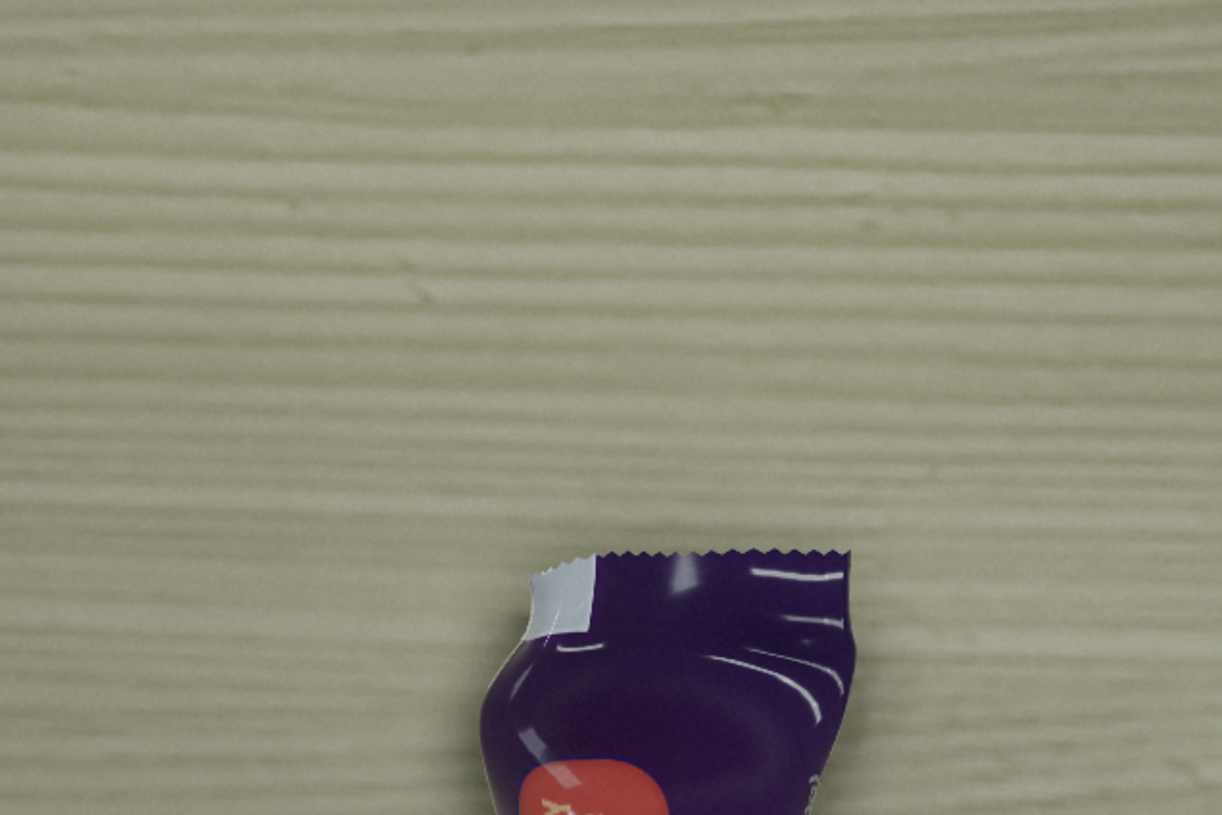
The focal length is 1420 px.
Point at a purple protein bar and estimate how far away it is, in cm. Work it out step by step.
Pixel: (673, 765)
Edges: (480, 741), (835, 741)
Size in pixels = 835 − 480 = 355 px
Real size ≈ 4.2 cm
Depth = focal length × real size / size in pixels = 1420 × 4.2 / 355 = 16.8 cm
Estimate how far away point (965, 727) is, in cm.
18.6
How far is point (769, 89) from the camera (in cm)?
22.5
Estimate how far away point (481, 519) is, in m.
0.198
